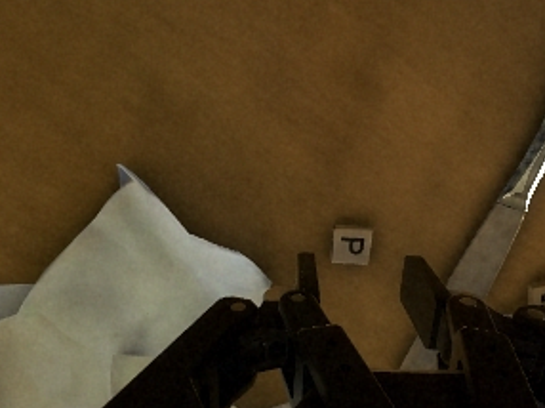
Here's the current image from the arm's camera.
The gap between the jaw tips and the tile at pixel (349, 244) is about 2 cm.
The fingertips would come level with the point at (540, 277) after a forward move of 3 cm.
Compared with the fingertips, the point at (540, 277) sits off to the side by 10 cm to the right.
